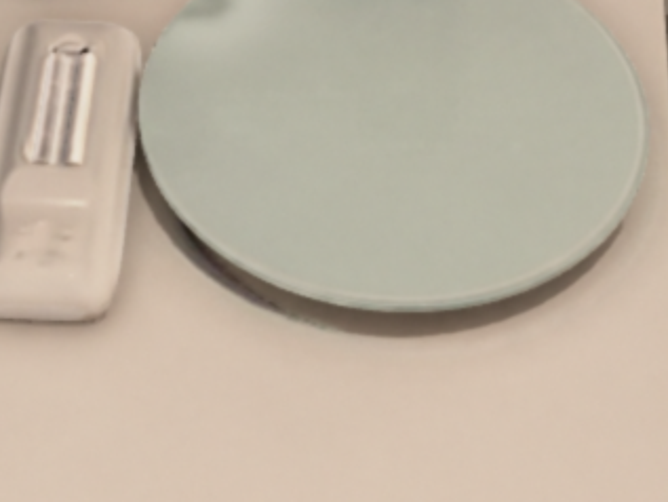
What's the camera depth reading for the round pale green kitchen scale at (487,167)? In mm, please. 627 mm
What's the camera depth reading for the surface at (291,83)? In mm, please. 650 mm
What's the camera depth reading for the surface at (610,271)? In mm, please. 622 mm
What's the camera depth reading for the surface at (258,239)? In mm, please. 602 mm
